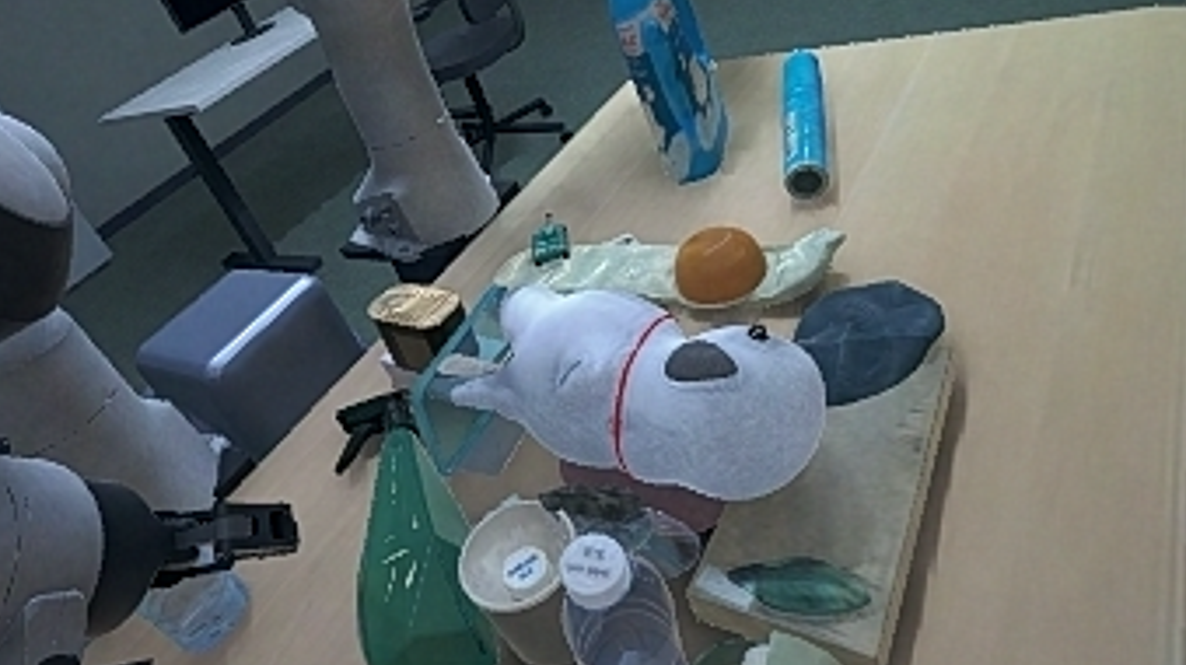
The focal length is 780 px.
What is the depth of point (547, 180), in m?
1.051
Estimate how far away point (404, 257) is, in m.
0.987
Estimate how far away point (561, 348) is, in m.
0.502
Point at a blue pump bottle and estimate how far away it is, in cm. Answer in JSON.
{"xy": [680, 127], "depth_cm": 88.0}
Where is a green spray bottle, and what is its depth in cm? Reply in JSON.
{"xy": [439, 652], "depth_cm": 45.8}
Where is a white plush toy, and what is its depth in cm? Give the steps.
Pixel: (603, 351)
Edge pixels: (511, 357), (821, 430)
Size in the image = √((821 − 511)² + (430 − 357)²) = 318 px
Real size ≈ 20.2 cm
Depth = focal length × real size / size in the image = 780 × 20.2 / 318 = 49.5 cm
